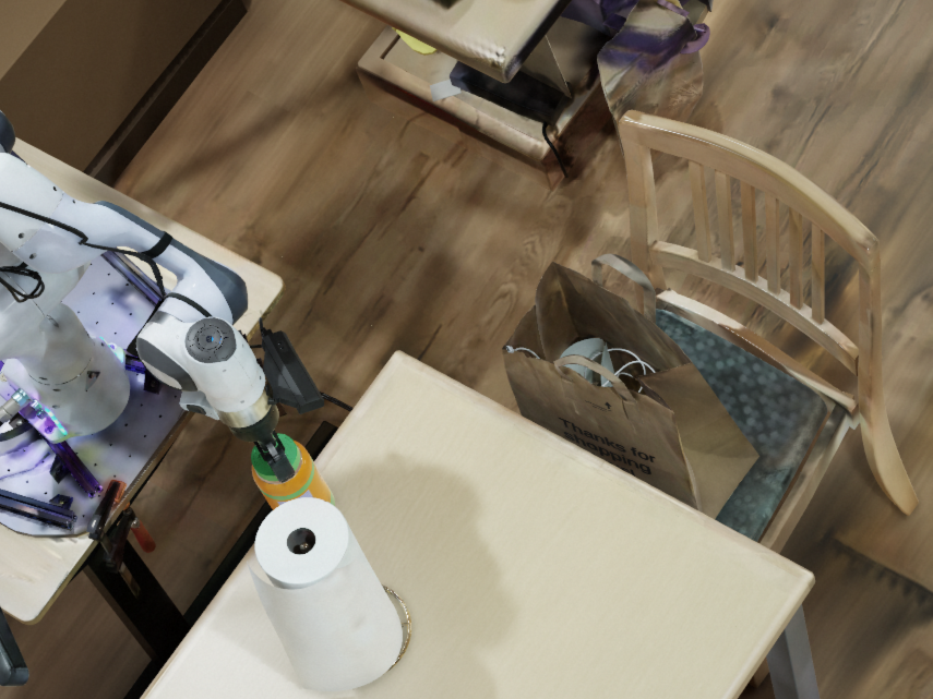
Looking at the picture, what's the actual width of the white paper towel roll @ (319, 545)? Answer in m. Leave out the unit. Answer: 0.16
